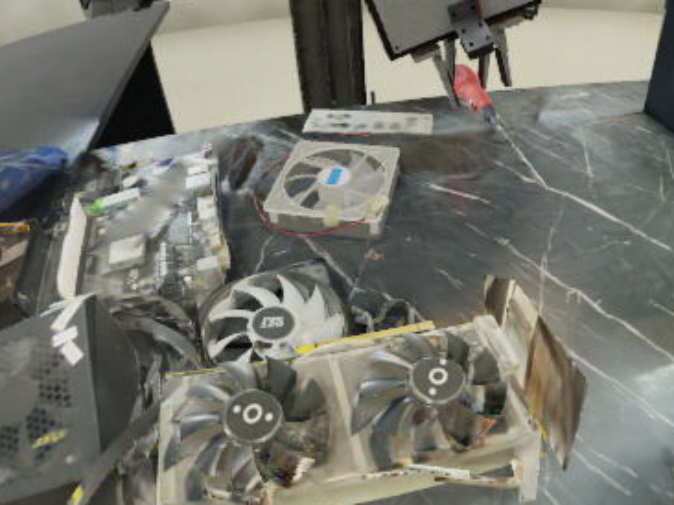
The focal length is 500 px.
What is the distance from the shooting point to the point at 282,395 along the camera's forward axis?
279 millimetres

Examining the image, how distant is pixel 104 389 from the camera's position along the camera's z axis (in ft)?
1.018

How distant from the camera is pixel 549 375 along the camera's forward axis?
0.286 meters

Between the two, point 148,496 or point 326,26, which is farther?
point 326,26

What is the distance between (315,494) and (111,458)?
0.398 ft

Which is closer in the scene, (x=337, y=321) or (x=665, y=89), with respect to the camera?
(x=337, y=321)

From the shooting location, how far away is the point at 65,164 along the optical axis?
635 mm

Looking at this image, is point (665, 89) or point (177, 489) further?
point (665, 89)

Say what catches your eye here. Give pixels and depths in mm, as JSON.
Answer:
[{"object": "motherboard", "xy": [179, 203], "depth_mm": 540}, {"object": "graphics card", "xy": [372, 400], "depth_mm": 283}, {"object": "grey computer fan", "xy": [371, 174], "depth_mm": 524}, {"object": "black power supply", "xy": [10, 450], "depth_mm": 266}]

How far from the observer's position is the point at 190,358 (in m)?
0.368

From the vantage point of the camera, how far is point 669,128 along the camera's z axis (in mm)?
565

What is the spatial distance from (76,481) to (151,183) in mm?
390

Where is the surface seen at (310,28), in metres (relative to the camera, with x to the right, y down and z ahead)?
(-0.068, -0.472, 0.989)

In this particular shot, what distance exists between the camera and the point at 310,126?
631 mm

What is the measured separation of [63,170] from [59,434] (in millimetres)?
469

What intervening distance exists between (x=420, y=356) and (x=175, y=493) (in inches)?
6.58

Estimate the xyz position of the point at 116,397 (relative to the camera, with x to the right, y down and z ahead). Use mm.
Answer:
(-160, 105, 329)

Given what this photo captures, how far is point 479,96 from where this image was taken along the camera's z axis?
0.493 metres
